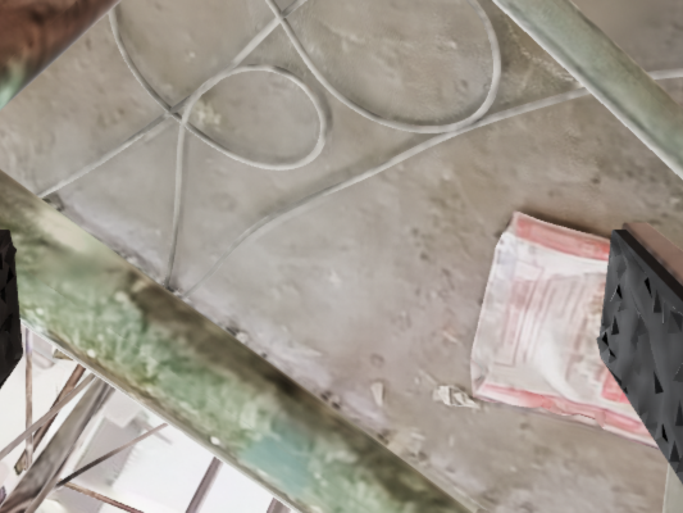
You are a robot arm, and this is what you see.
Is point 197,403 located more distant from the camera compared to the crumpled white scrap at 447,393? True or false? False.
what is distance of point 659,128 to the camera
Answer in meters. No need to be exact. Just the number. 0.69
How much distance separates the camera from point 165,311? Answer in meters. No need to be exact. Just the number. 0.35
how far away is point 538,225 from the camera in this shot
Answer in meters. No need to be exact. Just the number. 1.71
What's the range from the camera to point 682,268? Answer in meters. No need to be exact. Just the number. 0.14
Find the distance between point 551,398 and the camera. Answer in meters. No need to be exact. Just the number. 1.96
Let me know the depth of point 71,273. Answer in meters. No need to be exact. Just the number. 0.34
